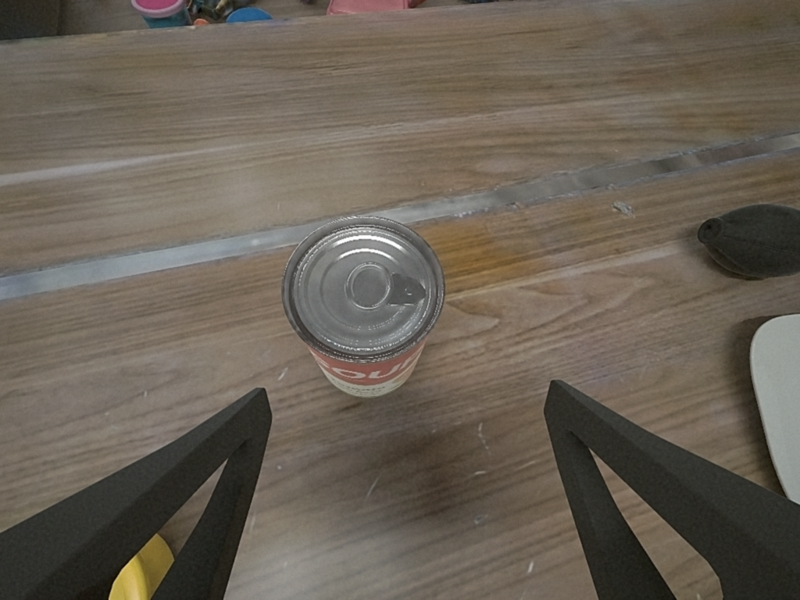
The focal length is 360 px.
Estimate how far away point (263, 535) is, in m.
0.197
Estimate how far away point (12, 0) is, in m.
0.431
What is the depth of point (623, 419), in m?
0.083
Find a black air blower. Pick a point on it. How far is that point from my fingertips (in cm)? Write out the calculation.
Where the fingertips would meet: at (406, 398), depth ≈ 11.5 cm
Black air blower: at (776, 230), depth ≈ 24.1 cm
Ahead = object depth − fingertip depth = 24.1 − 11.5 = 12.6 cm
Right of the fingertips ≈ 25.1 cm
Down from the fingertips ≈ -7.9 cm
Distance = √(ahead² + right² + down²) = √(12.6² + 25.1² + (-7.9)²) = 29.2 cm
